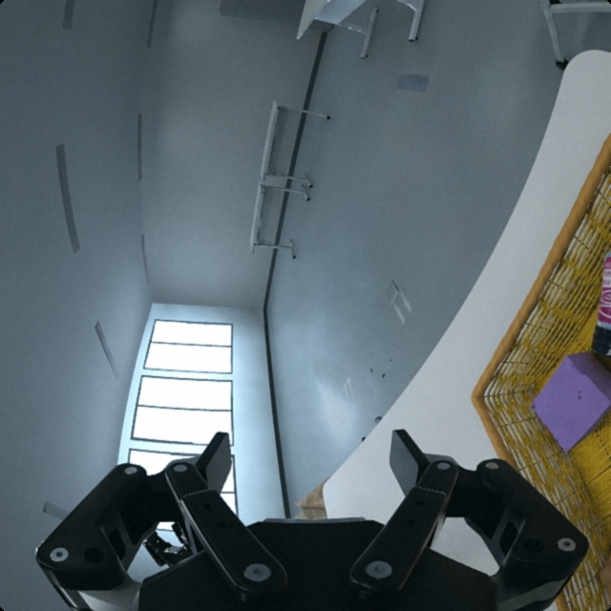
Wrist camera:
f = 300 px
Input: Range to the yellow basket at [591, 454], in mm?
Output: 157 millimeters.
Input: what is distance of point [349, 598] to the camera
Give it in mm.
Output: Depth: 40 millimeters.
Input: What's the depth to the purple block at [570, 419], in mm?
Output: I'd estimate 155 millimeters.
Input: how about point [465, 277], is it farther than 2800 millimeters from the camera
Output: No
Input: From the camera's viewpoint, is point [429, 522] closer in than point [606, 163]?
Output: Yes
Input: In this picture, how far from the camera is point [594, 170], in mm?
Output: Somewhere near 130 millimeters.
